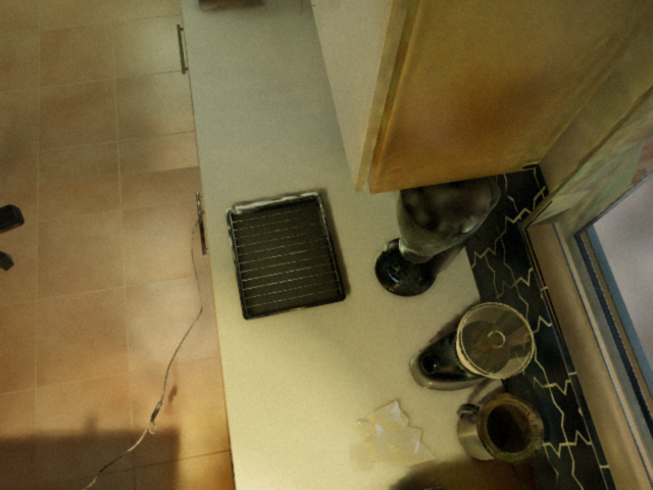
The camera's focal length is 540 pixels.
Distance from camera to the crumpled plastic bag at (378,439): does it exceed 300 cm? (Y/N)
N
Distance from camera to the dark grey appliance at (433,215): does it exceed 200 cm? (Y/N)
N
Distance from camera to the metallic container at (483,428): does it exceed 50 cm? (Y/N)
Y
